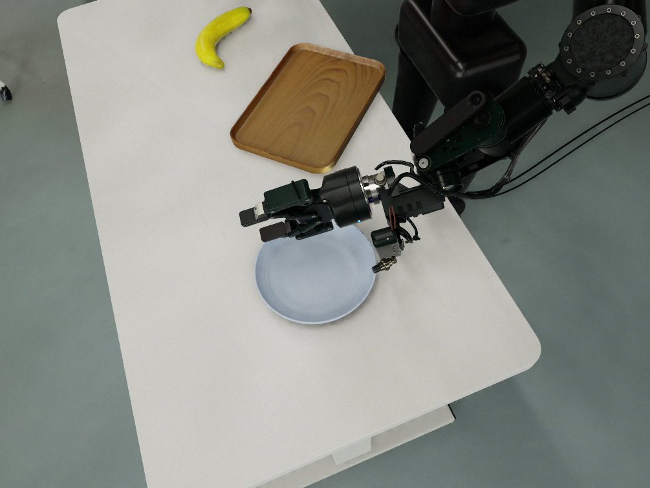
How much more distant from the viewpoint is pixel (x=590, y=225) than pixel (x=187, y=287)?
Approx. 84.8cm.

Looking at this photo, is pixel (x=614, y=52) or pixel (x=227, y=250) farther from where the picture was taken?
Pixel (x=227, y=250).

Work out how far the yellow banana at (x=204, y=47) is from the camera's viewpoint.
Approx. 112.2cm.

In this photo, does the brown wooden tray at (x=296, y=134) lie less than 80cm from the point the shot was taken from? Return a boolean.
False

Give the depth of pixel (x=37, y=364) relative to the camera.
Approx. 161.3cm.

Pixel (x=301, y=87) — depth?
Approx. 107.4cm.

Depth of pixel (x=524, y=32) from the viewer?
Approx. 220.7cm.

